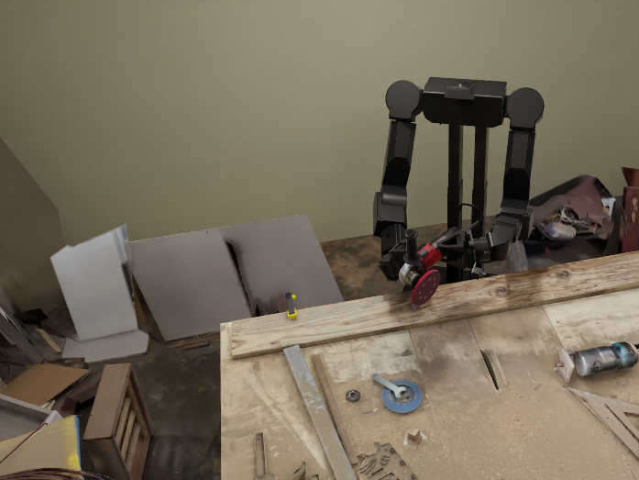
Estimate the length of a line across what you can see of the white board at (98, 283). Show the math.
True size ≈ 33.0 cm
Opposite edges: (61, 290), (132, 277)
Apparent size = √((132 − 61)² + (290 − 277)²) = 72 px
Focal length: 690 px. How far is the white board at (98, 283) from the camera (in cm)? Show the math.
Distance = focal length × true size / apparent size = 690 × 33.0 / 72 = 316.2 cm
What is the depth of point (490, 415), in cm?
180.1
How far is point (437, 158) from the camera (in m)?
3.729
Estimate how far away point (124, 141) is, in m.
3.391
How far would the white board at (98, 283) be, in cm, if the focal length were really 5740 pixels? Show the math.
Distance = focal length × true size / apparent size = 5740 × 33.0 / 72 = 2630.8 cm
